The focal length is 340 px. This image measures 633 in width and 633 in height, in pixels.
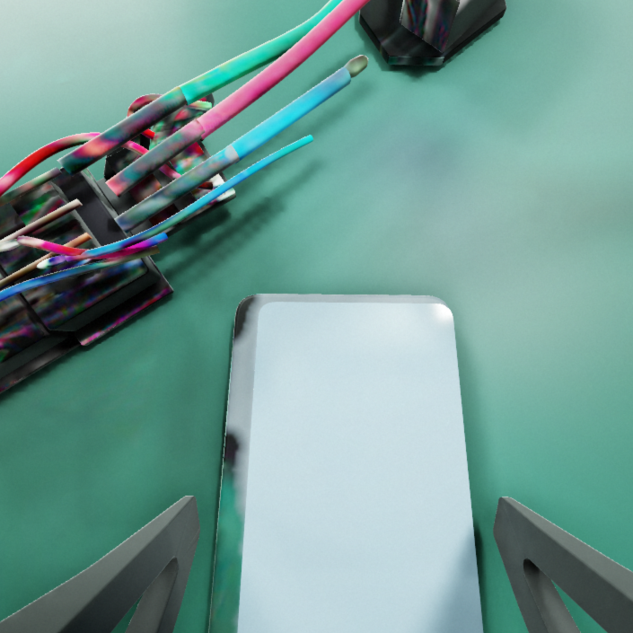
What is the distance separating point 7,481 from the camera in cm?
11.2

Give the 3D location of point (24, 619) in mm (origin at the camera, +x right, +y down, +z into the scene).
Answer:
(-45, 47, 52)

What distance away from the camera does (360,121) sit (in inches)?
6.03

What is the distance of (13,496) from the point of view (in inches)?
4.35

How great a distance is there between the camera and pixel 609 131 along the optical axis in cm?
14.9

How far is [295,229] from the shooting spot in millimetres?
138

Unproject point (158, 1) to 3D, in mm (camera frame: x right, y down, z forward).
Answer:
(-80, -159, 179)

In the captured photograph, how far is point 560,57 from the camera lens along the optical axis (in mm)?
162

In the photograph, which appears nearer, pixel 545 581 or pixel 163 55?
pixel 545 581

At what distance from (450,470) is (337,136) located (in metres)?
0.141

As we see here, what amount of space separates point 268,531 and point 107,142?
0.124 m

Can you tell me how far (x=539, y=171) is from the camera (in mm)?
143

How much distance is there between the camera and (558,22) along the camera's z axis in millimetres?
169

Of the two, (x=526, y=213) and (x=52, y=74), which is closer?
(x=526, y=213)

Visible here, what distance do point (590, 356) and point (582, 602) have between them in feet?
0.278

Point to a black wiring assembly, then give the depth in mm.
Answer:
[58, 221], 105 mm

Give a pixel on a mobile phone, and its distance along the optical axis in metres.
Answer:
(338, 531), 0.097 metres

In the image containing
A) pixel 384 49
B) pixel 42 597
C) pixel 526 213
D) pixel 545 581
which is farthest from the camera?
pixel 384 49

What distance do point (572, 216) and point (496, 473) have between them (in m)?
0.107
